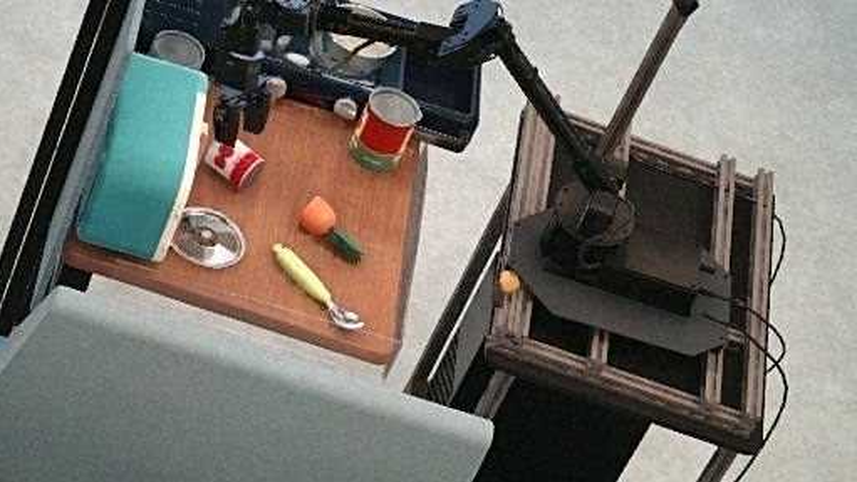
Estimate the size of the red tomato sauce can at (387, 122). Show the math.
Real size ≈ 10.4 cm
Edge pixels: (365, 167), (402, 92)
Apparent size = √((402 − 365)² + (167 − 92)²) = 84 px
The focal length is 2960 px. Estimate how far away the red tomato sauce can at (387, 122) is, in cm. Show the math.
Depth = focal length × real size ÷ apparent size = 2960 × 10.4 ÷ 84 = 366.5 cm
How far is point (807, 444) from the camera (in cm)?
462.9
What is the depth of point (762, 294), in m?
3.70
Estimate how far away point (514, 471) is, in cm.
404.0
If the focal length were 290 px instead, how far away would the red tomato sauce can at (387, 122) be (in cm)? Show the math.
Depth = focal length × real size ÷ apparent size = 290 × 10.4 ÷ 84 = 35.9 cm
